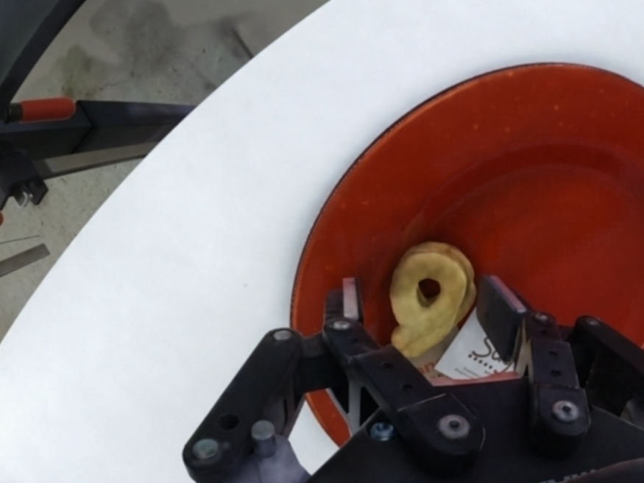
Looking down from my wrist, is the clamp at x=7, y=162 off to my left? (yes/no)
Yes.
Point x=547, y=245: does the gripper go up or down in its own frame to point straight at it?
It's up in the gripper's frame.
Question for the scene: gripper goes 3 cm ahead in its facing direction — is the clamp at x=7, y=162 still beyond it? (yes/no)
Yes.
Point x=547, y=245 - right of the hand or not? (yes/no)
Yes.
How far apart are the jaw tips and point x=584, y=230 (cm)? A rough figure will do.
Around 9 cm to point x=584, y=230.
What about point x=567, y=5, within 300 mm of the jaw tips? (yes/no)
Yes.
